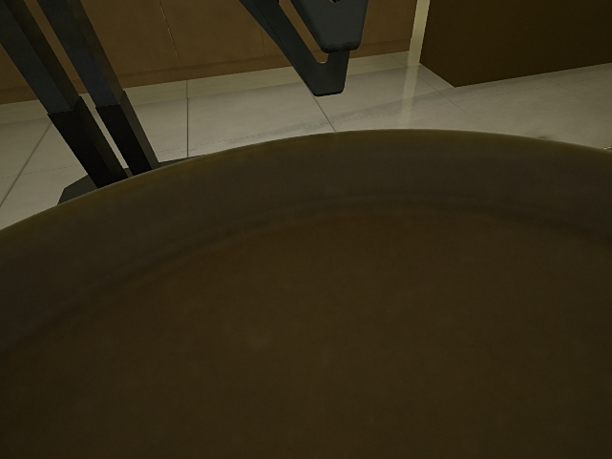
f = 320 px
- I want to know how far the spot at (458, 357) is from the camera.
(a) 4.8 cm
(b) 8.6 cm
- b
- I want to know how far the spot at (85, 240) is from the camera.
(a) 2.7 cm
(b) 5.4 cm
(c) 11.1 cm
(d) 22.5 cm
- c
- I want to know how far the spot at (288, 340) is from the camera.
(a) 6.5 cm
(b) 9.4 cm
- b
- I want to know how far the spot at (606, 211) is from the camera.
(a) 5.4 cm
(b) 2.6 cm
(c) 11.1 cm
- c
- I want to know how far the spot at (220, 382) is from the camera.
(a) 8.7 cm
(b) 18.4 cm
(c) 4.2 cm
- a
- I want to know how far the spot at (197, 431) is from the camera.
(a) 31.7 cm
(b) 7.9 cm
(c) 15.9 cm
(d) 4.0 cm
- b
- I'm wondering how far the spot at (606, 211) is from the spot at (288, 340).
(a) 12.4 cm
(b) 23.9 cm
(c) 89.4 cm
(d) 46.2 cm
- a
